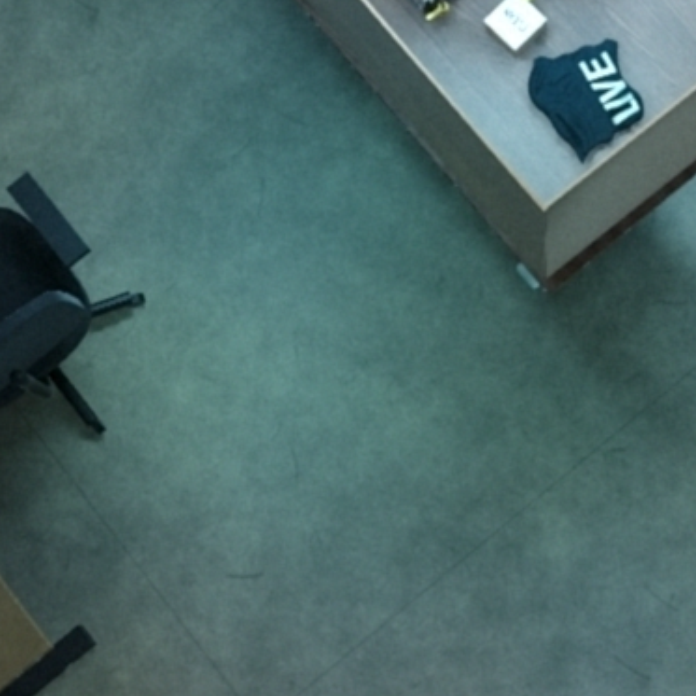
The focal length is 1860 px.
Relative to the camera, the box seen at 502,25 sits at a depth of 445 centimeters.
The camera is separated from pixel 372,502 by 510 centimeters.
Straight-line distance, pixel 657,445 to the box seen at 502,25: 128 centimeters.
Of pixel 32,273 and pixel 499,181, the one sitting further away is pixel 32,273.
The camera is separated from pixel 224,558 by 512 centimeters.
The depth at pixel 448,152 is 425 centimeters.
Relative to the camera, pixel 657,445 sits at a depth of 503 centimeters.
